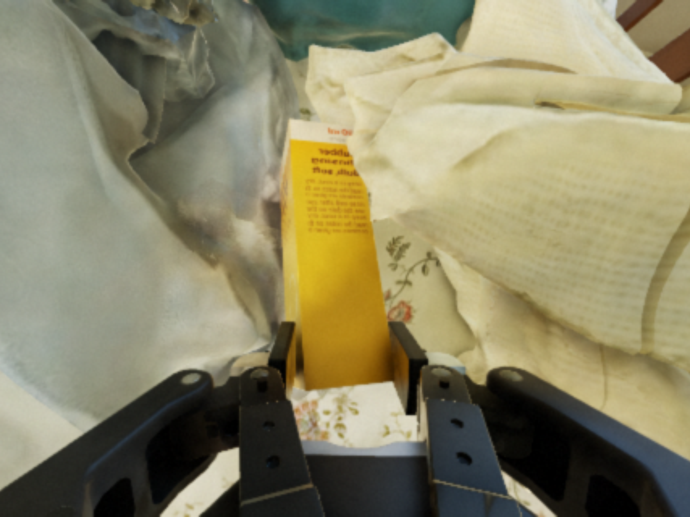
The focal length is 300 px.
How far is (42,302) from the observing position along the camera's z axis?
0.274ft

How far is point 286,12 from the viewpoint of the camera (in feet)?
0.62

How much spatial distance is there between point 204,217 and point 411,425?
0.23 metres

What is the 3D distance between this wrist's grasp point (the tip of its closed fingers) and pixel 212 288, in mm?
72

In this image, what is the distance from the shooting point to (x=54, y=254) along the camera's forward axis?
0.09 metres

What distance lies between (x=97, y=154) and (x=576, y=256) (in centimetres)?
16.7

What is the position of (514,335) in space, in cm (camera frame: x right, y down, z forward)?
(7.4, 3.4, 13.8)

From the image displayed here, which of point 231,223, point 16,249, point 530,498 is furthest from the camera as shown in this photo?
point 530,498

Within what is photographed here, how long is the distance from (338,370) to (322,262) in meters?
0.04

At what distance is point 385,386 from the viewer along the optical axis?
10.16 inches

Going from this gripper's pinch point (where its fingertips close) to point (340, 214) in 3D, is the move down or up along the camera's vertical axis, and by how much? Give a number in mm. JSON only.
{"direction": "up", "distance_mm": 58}

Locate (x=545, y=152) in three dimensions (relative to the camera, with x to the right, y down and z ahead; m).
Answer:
(0.057, -0.030, 0.091)

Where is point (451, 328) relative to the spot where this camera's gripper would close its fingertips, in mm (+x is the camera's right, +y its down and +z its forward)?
(94, 24, 130)

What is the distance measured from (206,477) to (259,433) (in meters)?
0.25

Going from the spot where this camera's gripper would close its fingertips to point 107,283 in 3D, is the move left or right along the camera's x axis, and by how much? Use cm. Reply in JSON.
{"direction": "left", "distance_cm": 8.4}

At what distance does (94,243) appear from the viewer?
0.328 ft

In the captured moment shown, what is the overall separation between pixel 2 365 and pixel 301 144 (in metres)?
0.13

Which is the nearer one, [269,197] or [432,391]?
[432,391]

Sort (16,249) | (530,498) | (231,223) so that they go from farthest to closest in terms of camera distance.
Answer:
(530,498) → (231,223) → (16,249)

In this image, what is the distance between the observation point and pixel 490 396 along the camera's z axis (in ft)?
0.30

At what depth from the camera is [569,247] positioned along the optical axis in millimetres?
101

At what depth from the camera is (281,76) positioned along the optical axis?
0.668 feet

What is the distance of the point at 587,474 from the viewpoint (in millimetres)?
70

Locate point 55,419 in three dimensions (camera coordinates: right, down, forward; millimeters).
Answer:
(-99, 55, 96)

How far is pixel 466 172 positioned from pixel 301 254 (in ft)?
0.23

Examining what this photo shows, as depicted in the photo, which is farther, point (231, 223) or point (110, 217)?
point (231, 223)

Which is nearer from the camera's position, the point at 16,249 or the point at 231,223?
the point at 16,249
